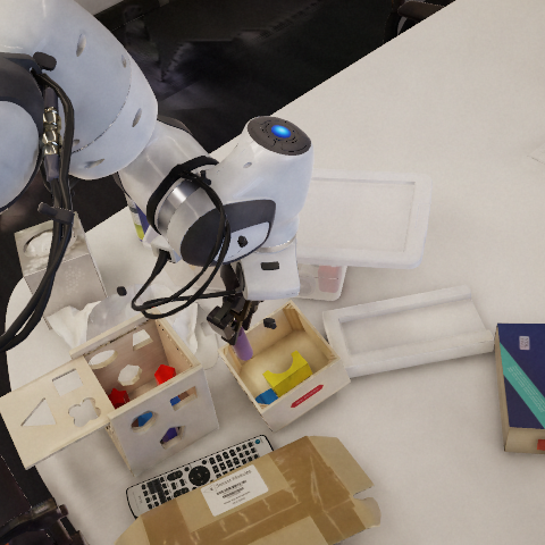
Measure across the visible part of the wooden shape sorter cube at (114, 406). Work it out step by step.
Actual span ~ 25.7 cm
Endpoints: (21, 461), (197, 359)
Span in the image = sqrt((197 - 21)**2 + (461 - 359)**2) = 203 px
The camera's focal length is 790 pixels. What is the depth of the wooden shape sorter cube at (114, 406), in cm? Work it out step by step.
Distance from the camera = focal length * actual span / span in the image = 790 * 25.7 / 203 = 100.0 cm
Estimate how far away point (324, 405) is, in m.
1.12
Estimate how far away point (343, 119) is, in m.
1.58
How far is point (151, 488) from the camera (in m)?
1.05
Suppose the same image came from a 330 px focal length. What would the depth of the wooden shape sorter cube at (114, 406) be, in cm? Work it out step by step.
Distance from the camera = focal length * actual span / span in the image = 330 * 25.7 / 203 = 41.8 cm
